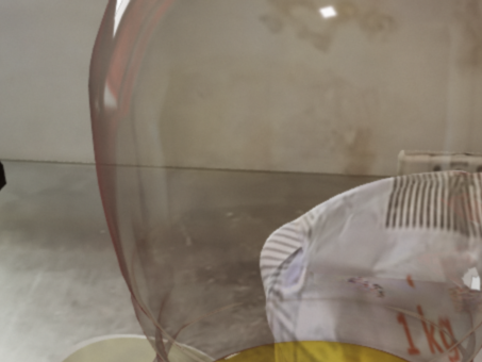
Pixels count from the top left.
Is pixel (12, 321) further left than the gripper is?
yes

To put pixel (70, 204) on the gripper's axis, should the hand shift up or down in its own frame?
Move down.

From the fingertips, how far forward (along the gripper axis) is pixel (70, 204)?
About 355 mm along the axis.

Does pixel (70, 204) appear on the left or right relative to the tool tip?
Left.

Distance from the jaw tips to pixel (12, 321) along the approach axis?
Estimated 232 mm.

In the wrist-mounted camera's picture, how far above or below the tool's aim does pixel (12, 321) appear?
About 183 mm down.

